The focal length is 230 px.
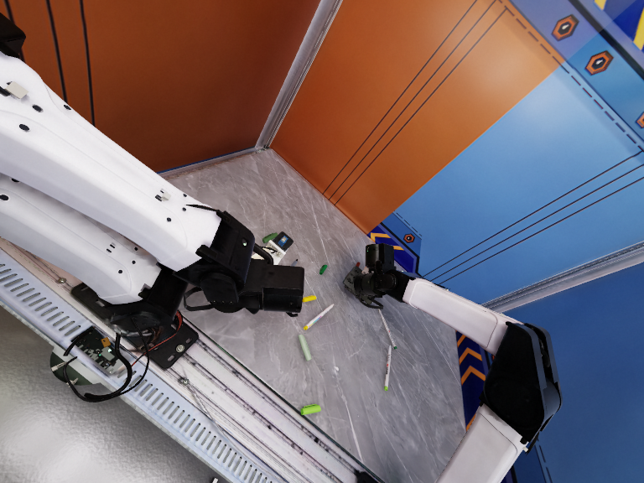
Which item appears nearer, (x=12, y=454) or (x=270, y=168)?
(x=12, y=454)

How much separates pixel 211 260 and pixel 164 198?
68 mm

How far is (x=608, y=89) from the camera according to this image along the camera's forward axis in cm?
58.3

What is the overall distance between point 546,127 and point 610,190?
10.78 inches

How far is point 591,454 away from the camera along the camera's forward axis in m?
0.512

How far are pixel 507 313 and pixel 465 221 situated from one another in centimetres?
42.4

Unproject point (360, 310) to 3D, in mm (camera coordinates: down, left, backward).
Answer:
(219, -121, -715)

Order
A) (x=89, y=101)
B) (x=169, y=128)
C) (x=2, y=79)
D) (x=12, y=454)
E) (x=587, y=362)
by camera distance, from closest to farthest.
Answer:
(x=2, y=79) → (x=12, y=454) → (x=89, y=101) → (x=169, y=128) → (x=587, y=362)

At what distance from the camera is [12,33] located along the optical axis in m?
0.151

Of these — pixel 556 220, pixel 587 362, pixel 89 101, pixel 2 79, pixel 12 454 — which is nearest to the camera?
pixel 2 79

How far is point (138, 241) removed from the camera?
0.212 meters

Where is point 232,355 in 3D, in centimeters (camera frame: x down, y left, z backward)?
(22.5, 17.7, -44.7)

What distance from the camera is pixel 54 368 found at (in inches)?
12.27

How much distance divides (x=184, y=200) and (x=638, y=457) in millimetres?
950

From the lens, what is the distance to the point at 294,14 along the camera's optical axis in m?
0.611

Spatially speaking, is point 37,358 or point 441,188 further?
point 441,188

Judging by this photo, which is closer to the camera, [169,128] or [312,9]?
[169,128]

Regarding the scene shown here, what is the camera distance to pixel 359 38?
71.8 cm

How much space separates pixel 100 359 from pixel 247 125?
77.4cm

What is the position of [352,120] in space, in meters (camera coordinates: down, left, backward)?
(-0.451, -0.114, -0.843)

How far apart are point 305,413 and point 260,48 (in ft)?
2.875

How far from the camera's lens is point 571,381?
0.624 metres

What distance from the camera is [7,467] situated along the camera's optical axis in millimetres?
254
